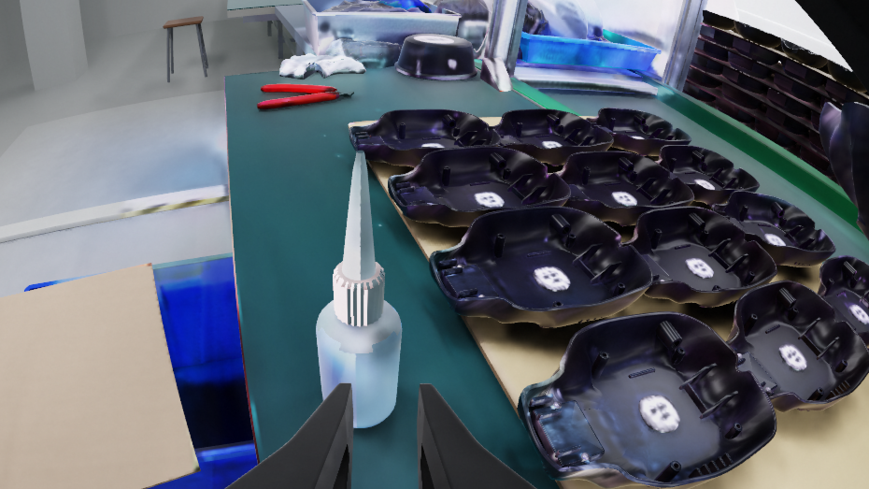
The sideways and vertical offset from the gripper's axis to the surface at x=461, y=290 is 37 mm right and 40 mm down.
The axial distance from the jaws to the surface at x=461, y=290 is 128 mm.
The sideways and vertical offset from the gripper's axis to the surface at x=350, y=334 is 14 mm left and 18 mm down.
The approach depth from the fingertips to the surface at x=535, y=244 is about 189 mm.
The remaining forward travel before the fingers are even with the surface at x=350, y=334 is 56 mm.
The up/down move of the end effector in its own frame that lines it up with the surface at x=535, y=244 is 41 mm down.
